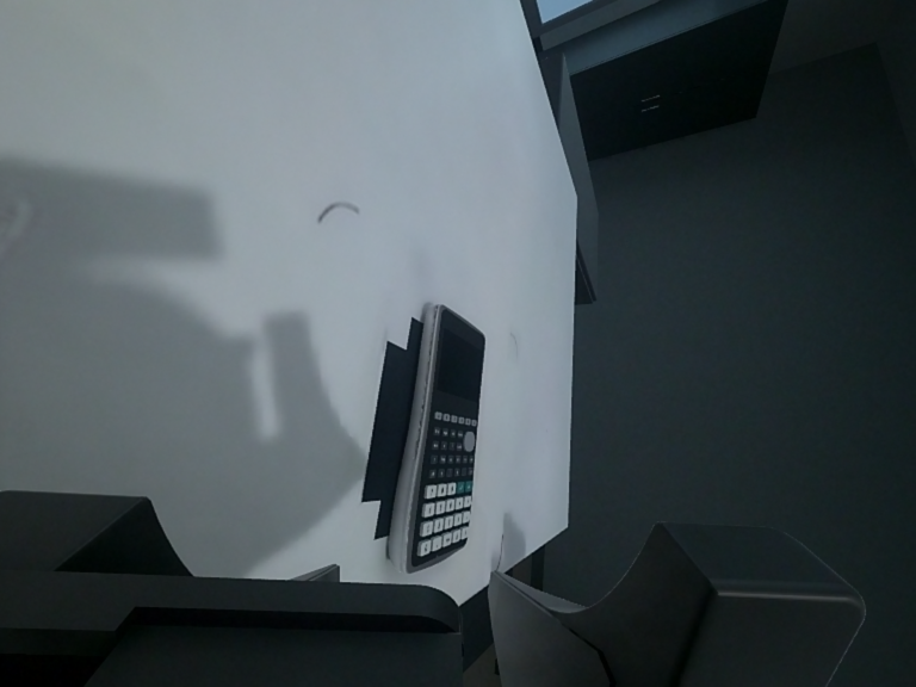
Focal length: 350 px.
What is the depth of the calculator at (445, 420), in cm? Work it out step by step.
Physical size: about 18.4 cm
Edge pixels: (424, 568), (460, 315)
Size in pixels = sqrt((460 - 424)^2 + (568 - 315)^2) = 256 px
Depth = focal length * physical size / size in pixels = 350 * 18.4 / 256 = 25.2 cm
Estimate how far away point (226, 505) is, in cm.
14.7
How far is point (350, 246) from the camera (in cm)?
21.3
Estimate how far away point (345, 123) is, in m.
0.21
